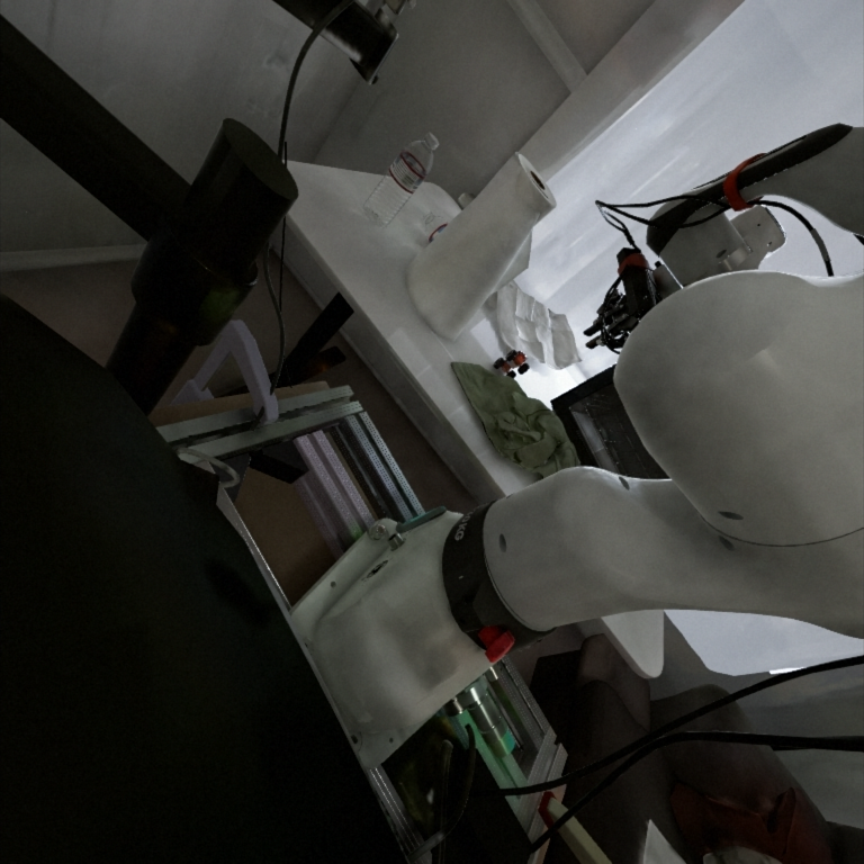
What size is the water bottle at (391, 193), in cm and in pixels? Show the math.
True span ≈ 17.9 cm
Edge pixels: (371, 222), (427, 145)
Span in the image = √((427 − 371)² + (222 − 145)²) = 95 px
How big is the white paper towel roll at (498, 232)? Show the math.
True span ≈ 34.8 cm
Edge pixels: (420, 316), (546, 183)
Span in the image = √((546 − 420)² + (316 − 183)²) = 183 px
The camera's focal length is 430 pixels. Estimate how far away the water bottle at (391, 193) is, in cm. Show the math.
Distance = focal length × true span ÷ span in the image = 430 × 17.9 ÷ 95 = 81.0 cm
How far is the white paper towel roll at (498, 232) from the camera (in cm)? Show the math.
Distance = focal length × true span ÷ span in the image = 430 × 34.8 ÷ 183 = 81.8 cm
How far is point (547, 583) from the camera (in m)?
0.295
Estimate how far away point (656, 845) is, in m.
1.005
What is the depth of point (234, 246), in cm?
17.0
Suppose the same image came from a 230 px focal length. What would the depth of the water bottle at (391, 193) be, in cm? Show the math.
Distance = focal length × true span ÷ span in the image = 230 × 17.9 ÷ 95 = 43.3 cm
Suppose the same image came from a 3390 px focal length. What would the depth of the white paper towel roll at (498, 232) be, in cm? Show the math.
Distance = focal length × true span ÷ span in the image = 3390 × 34.8 ÷ 183 = 644.7 cm
